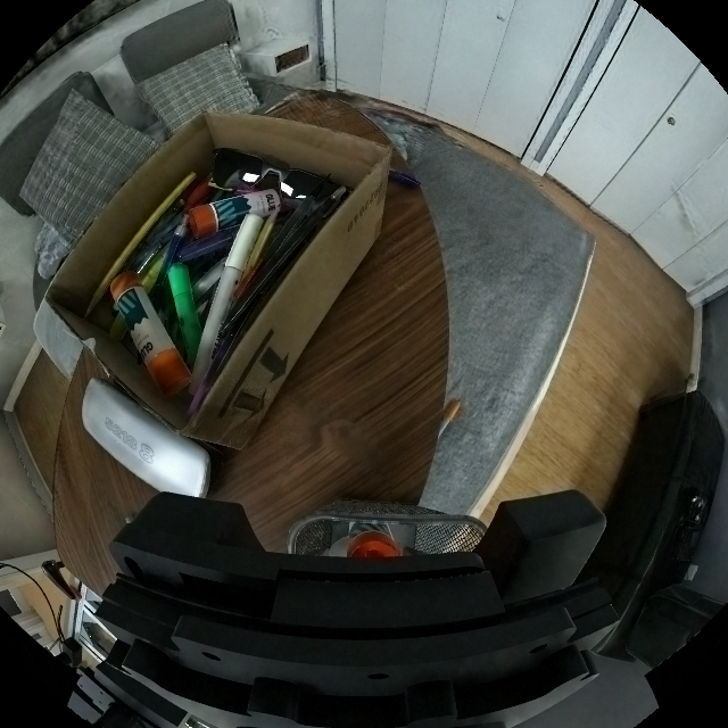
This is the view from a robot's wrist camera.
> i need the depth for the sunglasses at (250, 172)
0.219 m
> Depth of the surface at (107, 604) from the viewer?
0.026 m
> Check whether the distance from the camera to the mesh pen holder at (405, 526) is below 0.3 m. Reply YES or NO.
YES
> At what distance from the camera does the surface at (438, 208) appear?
0.879 m
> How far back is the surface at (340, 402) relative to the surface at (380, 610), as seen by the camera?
0.223 m
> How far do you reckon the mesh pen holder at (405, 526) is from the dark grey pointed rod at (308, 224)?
0.247 m
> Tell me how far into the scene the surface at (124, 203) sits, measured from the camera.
0.193 m
